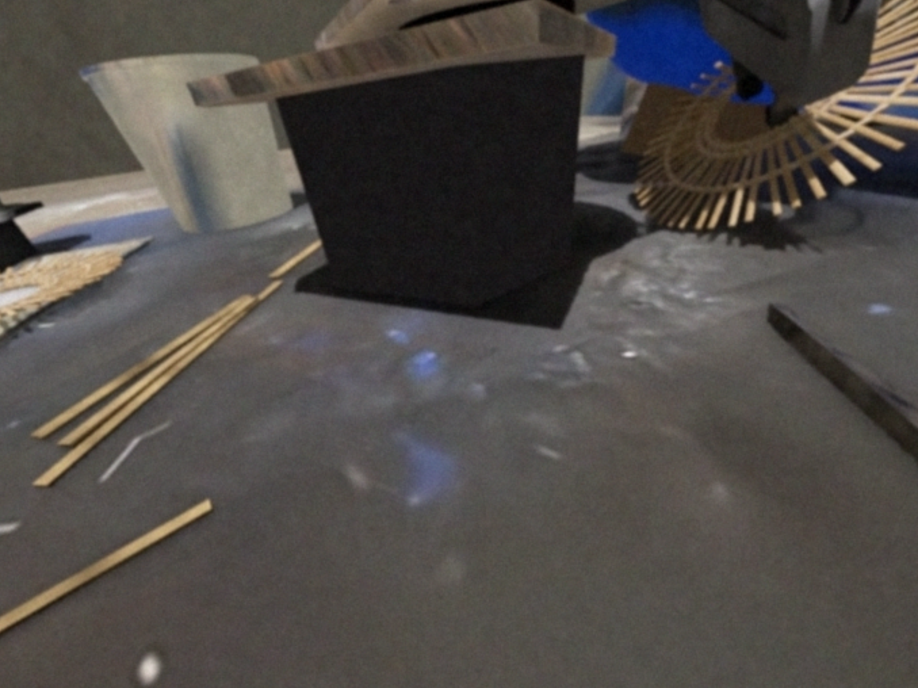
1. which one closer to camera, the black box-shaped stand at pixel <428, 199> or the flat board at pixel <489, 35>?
The flat board.
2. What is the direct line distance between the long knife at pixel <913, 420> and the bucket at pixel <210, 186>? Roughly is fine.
Roughly 76 cm.
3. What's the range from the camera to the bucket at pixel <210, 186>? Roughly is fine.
Roughly 57 cm.
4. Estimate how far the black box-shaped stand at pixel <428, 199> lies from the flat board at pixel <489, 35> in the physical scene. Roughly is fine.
Roughly 11 cm.
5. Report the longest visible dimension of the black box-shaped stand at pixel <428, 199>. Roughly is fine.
Roughly 22 cm.
